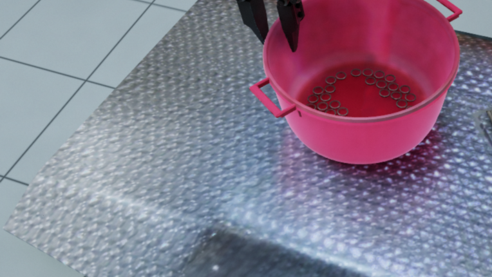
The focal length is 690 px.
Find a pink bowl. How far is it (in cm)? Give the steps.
Pixel: (347, 13)
Opposite edges: (266, 36), (446, 95)
Size in the image = sqrt((446 - 266)**2 + (95 - 36)**2) = 189 px
True size ~ 16.6 cm
Distance = focal length * true size / size in the image = 690 * 16.6 / 189 = 60.6 cm
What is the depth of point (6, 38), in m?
1.86
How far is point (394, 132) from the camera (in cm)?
55.7
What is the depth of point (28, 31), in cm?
187.6
